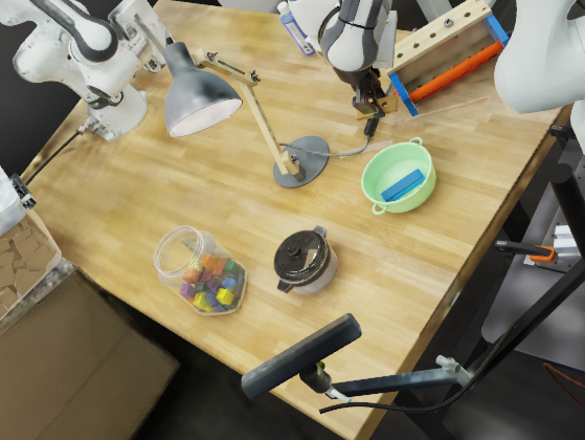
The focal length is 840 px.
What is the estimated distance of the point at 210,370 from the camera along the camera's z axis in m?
2.785

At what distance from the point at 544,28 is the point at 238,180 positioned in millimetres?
1043

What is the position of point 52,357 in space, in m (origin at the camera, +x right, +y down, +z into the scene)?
(-0.634, 0.365, 2.186)

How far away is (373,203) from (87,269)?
0.810 m

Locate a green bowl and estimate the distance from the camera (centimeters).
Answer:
(392, 163), 181.3 centimeters

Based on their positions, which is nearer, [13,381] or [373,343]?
[373,343]

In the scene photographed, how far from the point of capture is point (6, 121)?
3.150 meters

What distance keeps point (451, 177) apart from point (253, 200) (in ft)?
1.610

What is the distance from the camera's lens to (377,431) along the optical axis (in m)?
2.365

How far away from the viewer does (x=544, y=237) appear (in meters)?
1.546

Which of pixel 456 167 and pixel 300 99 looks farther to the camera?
pixel 300 99

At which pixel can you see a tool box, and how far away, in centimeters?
[443, 63], 191.2 centimeters

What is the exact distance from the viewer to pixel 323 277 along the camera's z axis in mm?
1707

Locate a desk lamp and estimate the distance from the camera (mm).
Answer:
(186, 104), 1526 mm

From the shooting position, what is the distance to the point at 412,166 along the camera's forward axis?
5.893 ft

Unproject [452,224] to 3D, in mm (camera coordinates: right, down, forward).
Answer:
(313, 9, 1665)

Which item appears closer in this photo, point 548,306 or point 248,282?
point 548,306

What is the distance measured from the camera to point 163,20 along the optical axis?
2673 mm

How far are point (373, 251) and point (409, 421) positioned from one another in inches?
22.17

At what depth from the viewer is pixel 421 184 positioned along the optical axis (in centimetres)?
175.6
